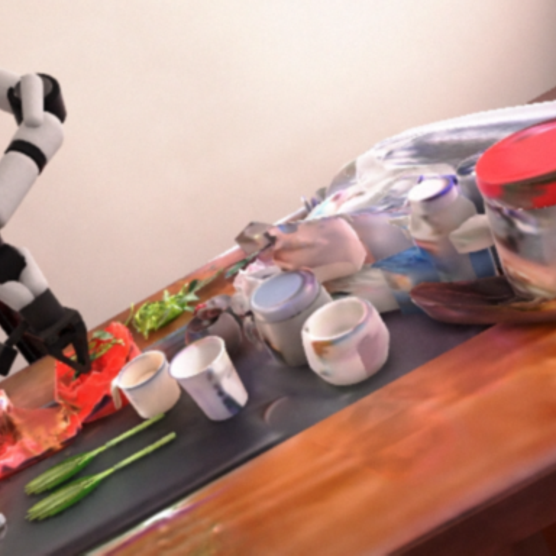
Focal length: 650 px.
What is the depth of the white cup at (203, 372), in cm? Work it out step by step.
Actual span ≈ 10.6 cm
Endpoints: (189, 344), (226, 418)
Span in pixels = √((226 − 189)² + (418 − 344)²) = 83 px
Distance from the camera = focal length × actual span / span in pixels = 650 × 10.6 / 83 = 83.0 cm
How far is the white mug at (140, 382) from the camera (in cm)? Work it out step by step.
Actual span ≈ 8.9 cm
Endpoints: (131, 360), (155, 415)
Span in pixels = √((155 − 131)² + (415 − 360)²) = 60 px
Distance from the camera = focal length × actual span / span in pixels = 650 × 8.9 / 60 = 96.4 cm
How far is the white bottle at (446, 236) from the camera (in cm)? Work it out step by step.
Actual span ≈ 7.9 cm
Endpoints: (423, 258), (476, 210)
Span in pixels = √((476 − 423)² + (258 − 210)²) = 72 px
Distance from the camera = focal length × actual span / span in pixels = 650 × 7.9 / 72 = 71.3 cm
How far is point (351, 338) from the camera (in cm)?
73.0
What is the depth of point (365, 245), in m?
0.924
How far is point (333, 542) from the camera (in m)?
0.589
